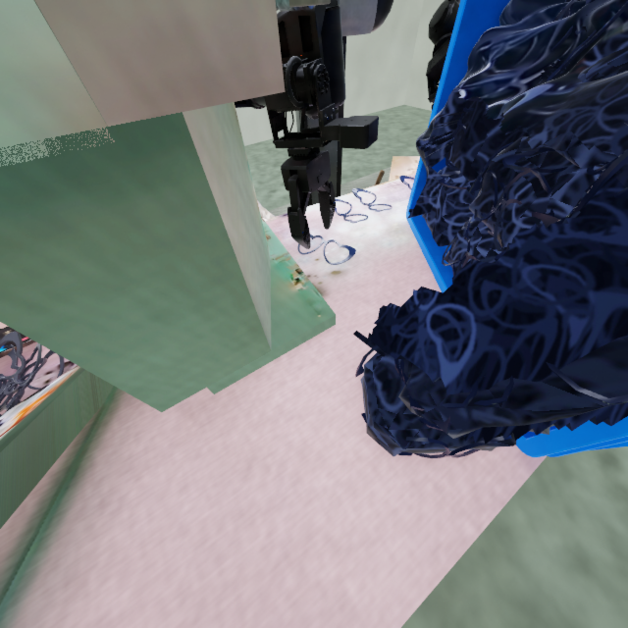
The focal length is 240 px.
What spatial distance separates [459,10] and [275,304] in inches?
20.68

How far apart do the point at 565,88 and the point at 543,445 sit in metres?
0.374

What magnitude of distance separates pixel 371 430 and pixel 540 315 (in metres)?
0.204

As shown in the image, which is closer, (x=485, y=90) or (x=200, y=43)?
(x=200, y=43)

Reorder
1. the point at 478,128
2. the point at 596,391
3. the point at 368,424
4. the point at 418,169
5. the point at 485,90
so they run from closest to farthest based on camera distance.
the point at 596,391, the point at 368,424, the point at 485,90, the point at 478,128, the point at 418,169

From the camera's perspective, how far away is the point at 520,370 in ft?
0.569

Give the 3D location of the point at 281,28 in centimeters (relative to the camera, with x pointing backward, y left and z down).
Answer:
(-34.4, 4.7, -40.5)

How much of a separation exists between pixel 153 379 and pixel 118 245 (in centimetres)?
16.2

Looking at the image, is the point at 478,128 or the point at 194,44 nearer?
the point at 194,44

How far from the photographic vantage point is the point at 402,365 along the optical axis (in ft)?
0.846

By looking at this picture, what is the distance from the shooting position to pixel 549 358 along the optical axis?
0.535ft

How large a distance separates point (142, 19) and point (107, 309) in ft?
0.585

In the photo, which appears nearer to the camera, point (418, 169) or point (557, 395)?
point (557, 395)

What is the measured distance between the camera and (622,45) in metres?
0.230

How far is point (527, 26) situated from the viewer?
1.068 feet

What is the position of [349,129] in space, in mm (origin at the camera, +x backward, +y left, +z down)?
(-337, -50, -258)

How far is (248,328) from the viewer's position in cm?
30.2

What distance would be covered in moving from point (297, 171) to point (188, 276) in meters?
0.296

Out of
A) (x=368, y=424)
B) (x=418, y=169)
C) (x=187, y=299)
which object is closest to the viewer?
(x=187, y=299)

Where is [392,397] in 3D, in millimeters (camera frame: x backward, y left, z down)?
(-260, -85, 90)

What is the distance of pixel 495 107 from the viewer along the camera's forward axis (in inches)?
12.26

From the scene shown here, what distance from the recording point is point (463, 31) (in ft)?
1.215

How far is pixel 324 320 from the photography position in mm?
395
